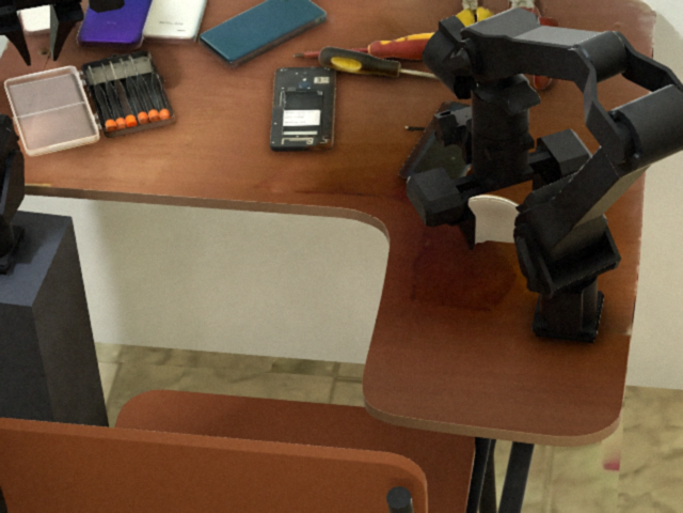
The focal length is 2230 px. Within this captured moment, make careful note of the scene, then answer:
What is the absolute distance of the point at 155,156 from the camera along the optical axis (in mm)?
2473

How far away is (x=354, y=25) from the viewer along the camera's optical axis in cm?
262.9

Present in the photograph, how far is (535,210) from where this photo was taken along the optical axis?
2148mm

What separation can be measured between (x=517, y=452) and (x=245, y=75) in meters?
0.641

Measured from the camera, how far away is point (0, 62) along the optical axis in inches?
102.74

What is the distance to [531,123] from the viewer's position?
248.3 centimetres

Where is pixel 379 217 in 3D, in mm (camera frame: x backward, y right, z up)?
(-2382, 40, 42)

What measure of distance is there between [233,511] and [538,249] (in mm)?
403

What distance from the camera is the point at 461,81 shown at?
2.215 meters

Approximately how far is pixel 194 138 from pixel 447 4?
14.54 inches

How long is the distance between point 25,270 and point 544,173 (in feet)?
1.823

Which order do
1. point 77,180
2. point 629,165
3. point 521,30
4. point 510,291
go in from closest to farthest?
point 629,165 → point 521,30 → point 510,291 → point 77,180

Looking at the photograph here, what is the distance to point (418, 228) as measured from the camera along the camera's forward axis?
93.20 inches

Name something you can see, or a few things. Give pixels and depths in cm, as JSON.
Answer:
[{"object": "teal phone", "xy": [269, 22], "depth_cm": 262.1}, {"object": "small black screwdriver", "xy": [120, 88], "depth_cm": 254.2}]

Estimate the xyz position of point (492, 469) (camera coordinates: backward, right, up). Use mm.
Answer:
(-2562, 174, -245)

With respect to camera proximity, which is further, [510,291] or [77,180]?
[77,180]

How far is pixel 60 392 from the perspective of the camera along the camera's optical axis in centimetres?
244.1

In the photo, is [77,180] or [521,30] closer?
[521,30]
